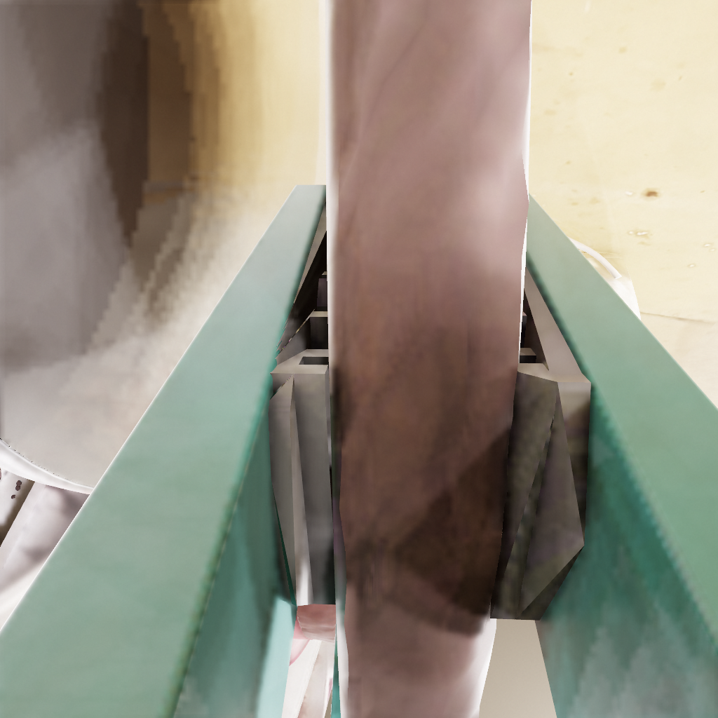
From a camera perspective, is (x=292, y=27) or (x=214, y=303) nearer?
(x=214, y=303)

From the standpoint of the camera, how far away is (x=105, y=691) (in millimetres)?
22

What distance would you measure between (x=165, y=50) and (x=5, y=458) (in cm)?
11.1

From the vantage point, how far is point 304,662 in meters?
0.763

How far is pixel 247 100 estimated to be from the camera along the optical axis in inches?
8.69

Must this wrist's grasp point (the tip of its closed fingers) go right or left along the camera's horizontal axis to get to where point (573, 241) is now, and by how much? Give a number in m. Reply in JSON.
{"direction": "right", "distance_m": 0.266}

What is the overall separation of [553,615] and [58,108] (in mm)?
135

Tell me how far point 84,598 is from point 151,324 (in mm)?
167

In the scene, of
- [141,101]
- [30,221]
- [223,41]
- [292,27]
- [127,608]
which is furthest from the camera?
[292,27]

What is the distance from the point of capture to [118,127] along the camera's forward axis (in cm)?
15.1

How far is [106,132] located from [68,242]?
0.029 meters

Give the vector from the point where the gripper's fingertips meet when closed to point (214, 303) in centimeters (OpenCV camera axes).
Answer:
(-5.8, -0.9, 14.1)

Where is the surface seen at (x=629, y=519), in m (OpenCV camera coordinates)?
(0.014, 0.008, 0.032)

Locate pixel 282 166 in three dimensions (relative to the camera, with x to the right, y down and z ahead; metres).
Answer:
(-0.033, -0.083, 0.267)

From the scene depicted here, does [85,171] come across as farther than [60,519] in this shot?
No

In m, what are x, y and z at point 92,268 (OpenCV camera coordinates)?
(-0.065, -0.022, 0.151)

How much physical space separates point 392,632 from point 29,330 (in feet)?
0.382

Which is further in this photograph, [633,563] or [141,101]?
[141,101]

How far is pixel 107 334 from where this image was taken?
162 mm

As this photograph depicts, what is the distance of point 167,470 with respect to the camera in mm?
32

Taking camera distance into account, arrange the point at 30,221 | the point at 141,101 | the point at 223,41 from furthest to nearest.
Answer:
1. the point at 223,41
2. the point at 141,101
3. the point at 30,221

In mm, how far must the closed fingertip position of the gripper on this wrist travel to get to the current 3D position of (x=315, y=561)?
44

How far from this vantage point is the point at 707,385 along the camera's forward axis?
3.778 feet

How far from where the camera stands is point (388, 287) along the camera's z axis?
0.126ft

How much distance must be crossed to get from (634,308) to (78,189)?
73.5cm

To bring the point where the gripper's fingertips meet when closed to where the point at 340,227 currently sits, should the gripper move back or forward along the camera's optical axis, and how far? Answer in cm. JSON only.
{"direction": "back", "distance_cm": 4.3}

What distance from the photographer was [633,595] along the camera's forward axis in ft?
0.102
